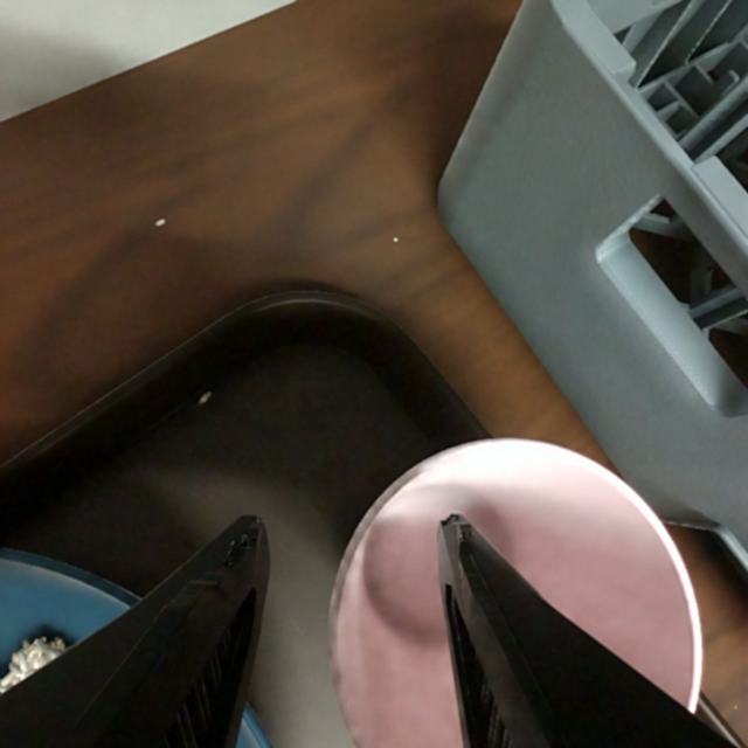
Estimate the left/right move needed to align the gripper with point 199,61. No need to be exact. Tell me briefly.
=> 0.08 metres to the left, approximately.
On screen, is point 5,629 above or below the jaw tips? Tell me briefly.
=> In the photo, point 5,629 is below the jaw tips.
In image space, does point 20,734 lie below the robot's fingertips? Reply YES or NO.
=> YES.
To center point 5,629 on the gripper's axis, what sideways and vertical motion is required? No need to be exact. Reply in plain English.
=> 0.12 metres to the left and 0.07 metres down to line up with point 5,629.
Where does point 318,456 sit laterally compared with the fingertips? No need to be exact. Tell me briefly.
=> That's 0.02 metres to the left.
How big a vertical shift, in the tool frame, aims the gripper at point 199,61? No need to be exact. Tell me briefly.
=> About 0.10 metres up.
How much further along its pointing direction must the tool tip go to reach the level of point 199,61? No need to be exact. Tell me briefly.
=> Approximately 0.19 metres.
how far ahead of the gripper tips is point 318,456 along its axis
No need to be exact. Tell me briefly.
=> Around 0.08 metres to go.
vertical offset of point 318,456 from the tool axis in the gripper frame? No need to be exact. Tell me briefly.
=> Move 0.04 metres down.
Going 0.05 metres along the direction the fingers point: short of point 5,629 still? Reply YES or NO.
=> NO.
